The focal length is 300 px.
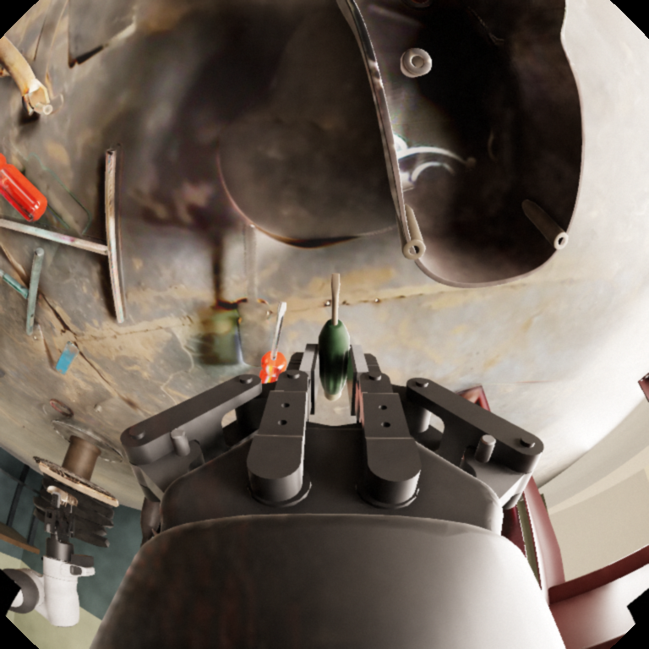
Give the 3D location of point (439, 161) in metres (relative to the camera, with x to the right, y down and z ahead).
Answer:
(0.080, -0.113, 0.176)

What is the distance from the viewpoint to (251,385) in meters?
0.108

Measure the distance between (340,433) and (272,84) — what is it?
0.198 metres

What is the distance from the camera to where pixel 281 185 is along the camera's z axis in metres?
0.196

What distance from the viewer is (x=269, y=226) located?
21.8cm

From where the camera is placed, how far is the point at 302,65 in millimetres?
136

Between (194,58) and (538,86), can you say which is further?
(194,58)

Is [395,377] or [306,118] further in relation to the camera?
[395,377]

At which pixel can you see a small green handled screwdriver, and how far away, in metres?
[331, 370], 0.154 metres

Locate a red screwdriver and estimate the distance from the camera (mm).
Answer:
[35,203], 161 mm

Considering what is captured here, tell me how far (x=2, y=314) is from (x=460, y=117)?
0.640 meters

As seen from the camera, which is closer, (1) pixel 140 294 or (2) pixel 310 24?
(2) pixel 310 24

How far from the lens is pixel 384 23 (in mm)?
111

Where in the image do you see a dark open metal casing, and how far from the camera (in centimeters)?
(511, 167), 17.1 centimeters

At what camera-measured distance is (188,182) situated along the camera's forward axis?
0.621ft

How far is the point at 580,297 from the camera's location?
0.258 m

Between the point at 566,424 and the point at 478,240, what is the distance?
629mm

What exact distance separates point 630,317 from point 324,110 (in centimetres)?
49.0

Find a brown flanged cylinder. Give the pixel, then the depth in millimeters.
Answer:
(89,446), 552 millimeters

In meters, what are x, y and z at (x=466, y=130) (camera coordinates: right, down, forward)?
(0.097, -0.133, 0.158)

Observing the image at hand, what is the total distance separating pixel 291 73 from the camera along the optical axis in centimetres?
14.0
